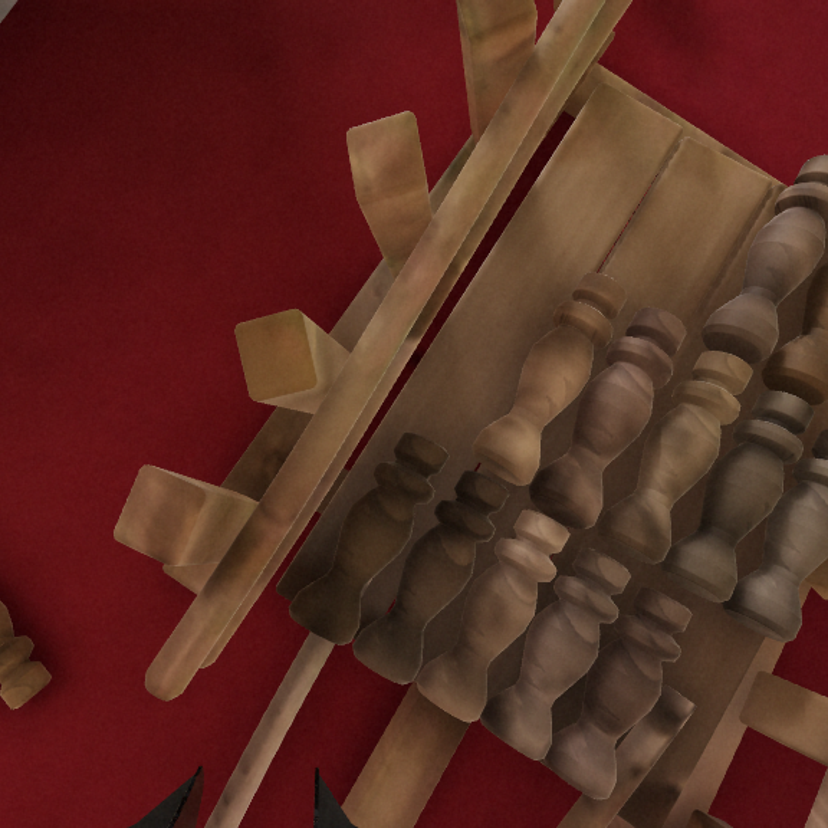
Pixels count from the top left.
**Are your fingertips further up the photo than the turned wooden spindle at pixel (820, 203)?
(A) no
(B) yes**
A

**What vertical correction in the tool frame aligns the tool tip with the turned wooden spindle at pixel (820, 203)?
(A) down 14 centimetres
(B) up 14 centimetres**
B

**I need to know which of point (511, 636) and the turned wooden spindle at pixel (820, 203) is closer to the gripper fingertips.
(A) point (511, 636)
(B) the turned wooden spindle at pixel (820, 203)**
A

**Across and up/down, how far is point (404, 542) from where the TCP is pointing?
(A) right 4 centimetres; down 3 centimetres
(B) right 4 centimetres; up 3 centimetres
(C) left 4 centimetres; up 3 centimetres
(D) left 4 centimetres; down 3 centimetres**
B

